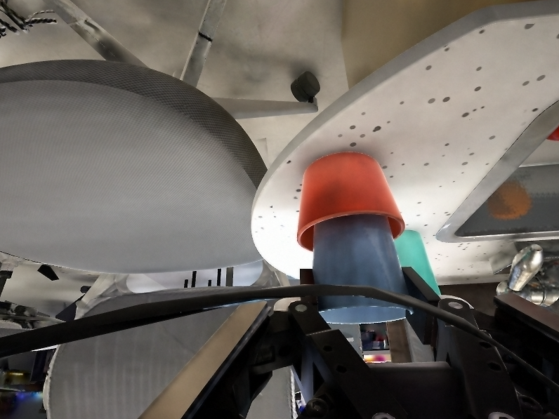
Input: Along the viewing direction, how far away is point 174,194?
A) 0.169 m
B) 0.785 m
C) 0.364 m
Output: C
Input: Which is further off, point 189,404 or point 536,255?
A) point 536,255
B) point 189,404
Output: A
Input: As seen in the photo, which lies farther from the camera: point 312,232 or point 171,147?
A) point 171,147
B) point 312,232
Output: A
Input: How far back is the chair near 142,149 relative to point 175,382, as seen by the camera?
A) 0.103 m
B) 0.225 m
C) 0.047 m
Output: B
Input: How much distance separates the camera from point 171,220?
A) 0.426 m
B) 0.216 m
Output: A
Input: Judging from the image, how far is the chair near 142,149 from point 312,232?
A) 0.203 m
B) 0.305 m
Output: A
